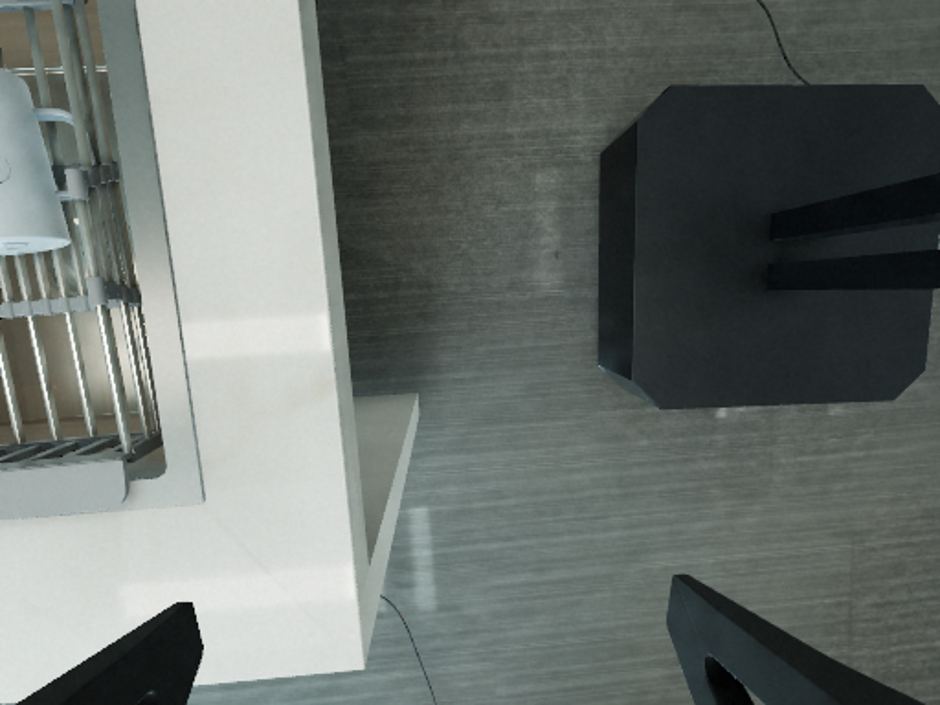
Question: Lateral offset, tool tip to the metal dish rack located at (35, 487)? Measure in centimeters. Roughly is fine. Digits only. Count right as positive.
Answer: -29

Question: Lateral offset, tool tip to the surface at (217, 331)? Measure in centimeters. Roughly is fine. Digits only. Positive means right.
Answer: -16

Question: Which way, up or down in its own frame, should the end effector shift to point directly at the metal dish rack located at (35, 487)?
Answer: down

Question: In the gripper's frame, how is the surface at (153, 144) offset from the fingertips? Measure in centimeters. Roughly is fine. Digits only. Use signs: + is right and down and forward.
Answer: (-19, -12, 28)

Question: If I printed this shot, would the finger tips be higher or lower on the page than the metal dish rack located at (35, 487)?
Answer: lower

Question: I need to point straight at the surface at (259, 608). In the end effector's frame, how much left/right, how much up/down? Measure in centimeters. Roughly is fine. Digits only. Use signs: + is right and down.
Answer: (-14, 22)

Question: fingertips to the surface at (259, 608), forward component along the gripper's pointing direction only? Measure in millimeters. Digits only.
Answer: 218

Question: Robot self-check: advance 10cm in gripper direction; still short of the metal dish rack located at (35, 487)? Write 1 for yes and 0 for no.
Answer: 1

